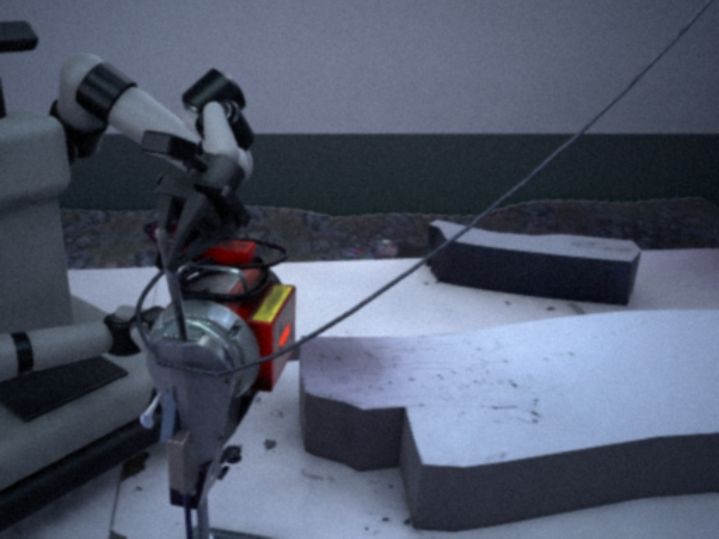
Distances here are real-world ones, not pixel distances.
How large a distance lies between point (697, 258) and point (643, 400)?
1.27 m

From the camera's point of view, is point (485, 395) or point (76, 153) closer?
point (76, 153)

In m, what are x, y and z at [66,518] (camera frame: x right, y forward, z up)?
(-0.506, 1.232, -0.431)

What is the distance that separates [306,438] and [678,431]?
2.278 feet

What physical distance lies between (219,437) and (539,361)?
825 mm

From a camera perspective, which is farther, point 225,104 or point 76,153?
point 76,153

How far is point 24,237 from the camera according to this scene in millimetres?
1199

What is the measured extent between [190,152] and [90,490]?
818 mm

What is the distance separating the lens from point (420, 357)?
1499 millimetres

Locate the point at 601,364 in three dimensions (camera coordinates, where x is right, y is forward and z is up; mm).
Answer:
(511, 1503, -200)

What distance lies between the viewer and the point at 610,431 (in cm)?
128.6

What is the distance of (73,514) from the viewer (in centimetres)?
124.2

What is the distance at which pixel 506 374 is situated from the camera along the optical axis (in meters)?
1.45

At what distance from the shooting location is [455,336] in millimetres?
1589

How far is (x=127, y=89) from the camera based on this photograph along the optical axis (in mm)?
1176

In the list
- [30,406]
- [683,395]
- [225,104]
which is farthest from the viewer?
[683,395]

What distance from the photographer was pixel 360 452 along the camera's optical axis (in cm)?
135.6
